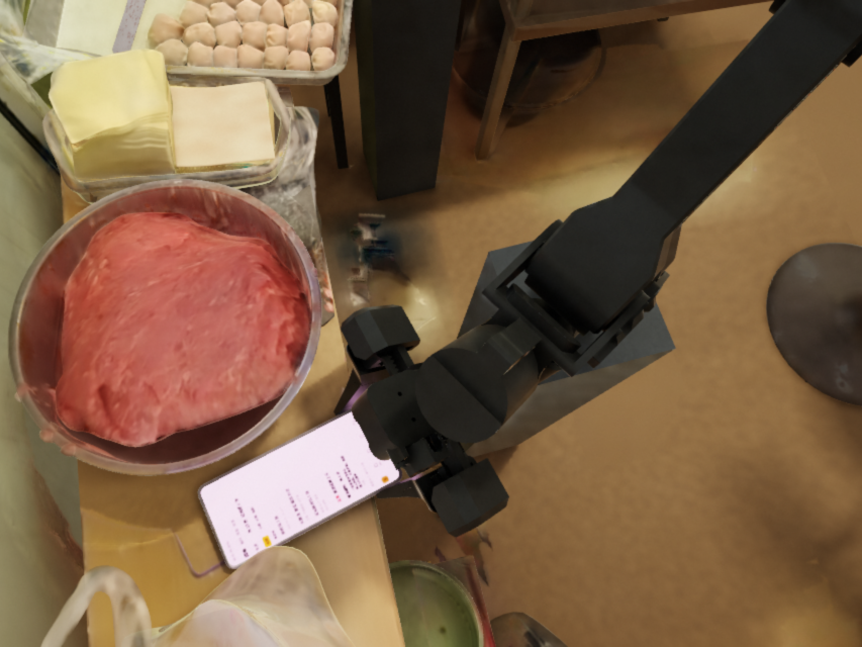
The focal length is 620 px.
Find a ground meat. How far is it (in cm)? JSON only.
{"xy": [172, 293], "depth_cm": 49.0}
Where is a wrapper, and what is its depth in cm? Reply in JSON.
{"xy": [202, 126], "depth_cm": 60.2}
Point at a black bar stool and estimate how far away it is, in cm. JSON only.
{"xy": [829, 340], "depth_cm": 132.2}
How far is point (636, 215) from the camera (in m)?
0.357
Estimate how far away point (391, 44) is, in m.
0.988
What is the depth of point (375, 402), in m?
0.414
